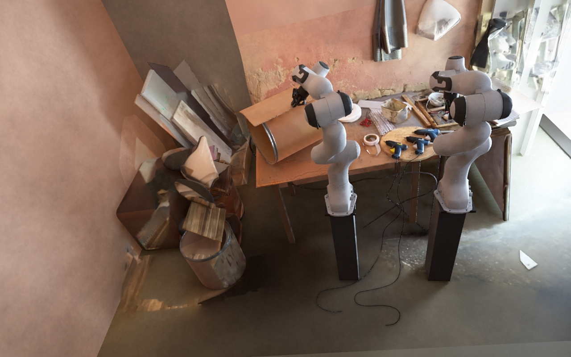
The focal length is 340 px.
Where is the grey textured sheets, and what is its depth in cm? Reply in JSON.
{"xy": [389, 47], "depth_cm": 238.8}
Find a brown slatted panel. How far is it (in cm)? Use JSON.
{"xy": [213, 226], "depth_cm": 241.0}
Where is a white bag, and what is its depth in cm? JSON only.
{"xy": [438, 11], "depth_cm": 229.4}
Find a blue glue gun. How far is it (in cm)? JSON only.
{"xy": [419, 142], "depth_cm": 217.9}
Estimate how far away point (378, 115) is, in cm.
254.7
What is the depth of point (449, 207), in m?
1.776
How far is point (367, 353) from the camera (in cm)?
209.0
